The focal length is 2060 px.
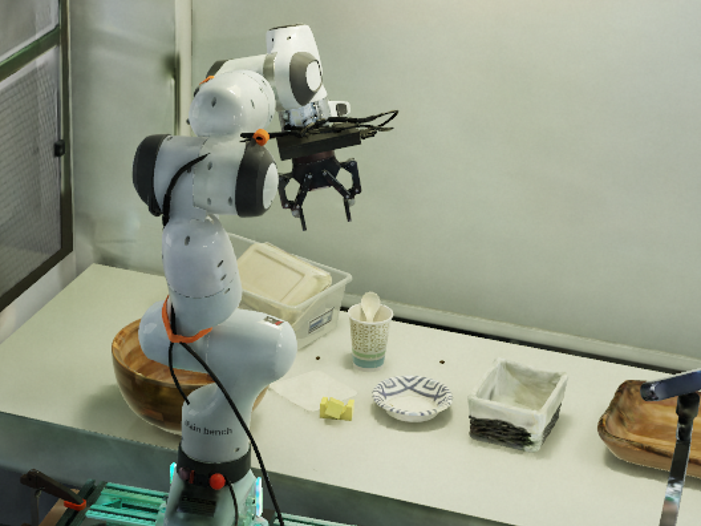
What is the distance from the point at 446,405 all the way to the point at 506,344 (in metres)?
0.357

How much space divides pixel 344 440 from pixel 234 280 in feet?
2.477

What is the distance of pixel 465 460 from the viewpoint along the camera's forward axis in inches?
146.62

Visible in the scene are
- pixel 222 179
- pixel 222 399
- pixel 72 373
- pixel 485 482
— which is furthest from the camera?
pixel 72 373

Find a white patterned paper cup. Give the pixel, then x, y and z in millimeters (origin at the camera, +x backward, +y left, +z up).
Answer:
(361, 336), at (-3977, -22, -143)

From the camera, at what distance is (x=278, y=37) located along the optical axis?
11.202ft

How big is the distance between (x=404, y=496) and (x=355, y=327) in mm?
476

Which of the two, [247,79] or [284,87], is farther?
[284,87]

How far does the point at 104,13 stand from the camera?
4177mm

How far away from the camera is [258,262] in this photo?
13.667ft

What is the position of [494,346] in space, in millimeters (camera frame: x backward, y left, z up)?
(-4136, -290, -167)

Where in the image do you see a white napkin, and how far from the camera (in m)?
(300, 393), 3.923 m

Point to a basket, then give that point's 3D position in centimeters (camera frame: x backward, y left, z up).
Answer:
(515,409), at (-372.5, -29.9, -26.6)

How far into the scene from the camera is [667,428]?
383.4 centimetres

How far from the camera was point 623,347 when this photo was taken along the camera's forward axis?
415.2 centimetres

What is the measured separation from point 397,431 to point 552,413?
28.8 cm

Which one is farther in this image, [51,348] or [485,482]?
[51,348]

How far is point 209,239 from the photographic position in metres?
3.015

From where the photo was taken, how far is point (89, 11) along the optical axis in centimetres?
418.7

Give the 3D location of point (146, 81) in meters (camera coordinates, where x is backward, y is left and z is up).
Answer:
(-4.206, 0.417, 0.371)
